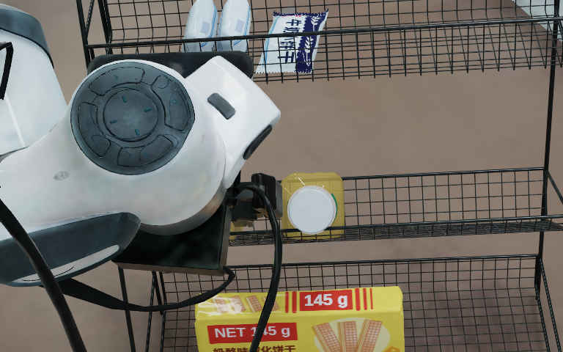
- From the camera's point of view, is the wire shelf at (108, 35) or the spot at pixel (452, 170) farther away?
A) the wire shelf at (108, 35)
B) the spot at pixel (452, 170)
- B
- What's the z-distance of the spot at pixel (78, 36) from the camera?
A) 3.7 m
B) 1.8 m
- B
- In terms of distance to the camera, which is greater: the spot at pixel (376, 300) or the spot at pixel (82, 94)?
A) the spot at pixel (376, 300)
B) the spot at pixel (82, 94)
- A
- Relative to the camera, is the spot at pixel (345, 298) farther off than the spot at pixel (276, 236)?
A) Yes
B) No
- A
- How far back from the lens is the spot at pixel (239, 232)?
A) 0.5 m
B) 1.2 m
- B
